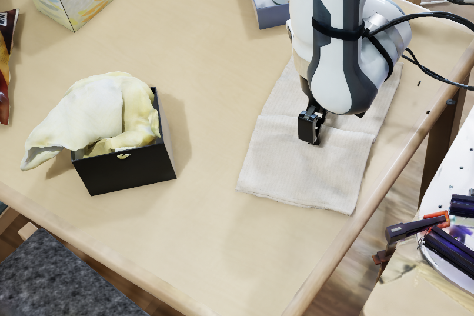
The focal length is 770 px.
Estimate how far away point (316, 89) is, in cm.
105.6
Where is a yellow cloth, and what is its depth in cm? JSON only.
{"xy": [80, 123], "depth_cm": 124.9}
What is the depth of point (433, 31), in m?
1.473
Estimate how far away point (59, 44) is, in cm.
151.1
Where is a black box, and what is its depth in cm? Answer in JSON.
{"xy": [109, 179], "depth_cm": 129.7}
